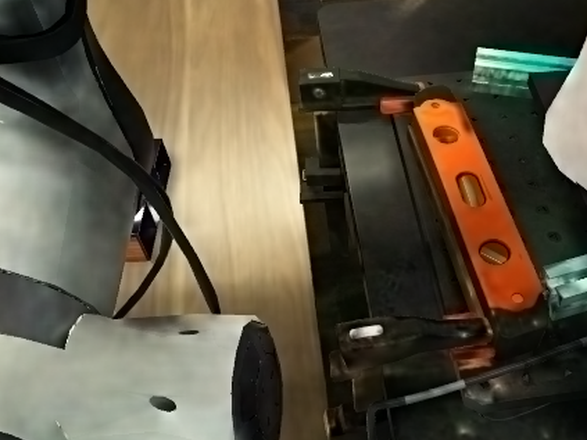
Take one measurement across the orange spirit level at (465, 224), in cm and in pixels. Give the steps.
Actual size ≈ 4.7 cm
Opposite edges: (442, 234), (507, 207)
Apparent size = √((507 - 442)² + (234 - 207)²) = 70 px
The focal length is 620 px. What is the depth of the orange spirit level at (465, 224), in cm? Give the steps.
Distance from the camera = focal length × actual size / apparent size = 620 × 4.7 / 70 = 41.6 cm
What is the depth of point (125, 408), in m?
0.22
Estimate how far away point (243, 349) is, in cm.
25.7
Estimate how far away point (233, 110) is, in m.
0.67
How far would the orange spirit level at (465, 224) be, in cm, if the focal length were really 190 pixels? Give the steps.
Distance from the camera = focal length × actual size / apparent size = 190 × 4.7 / 70 = 12.8 cm
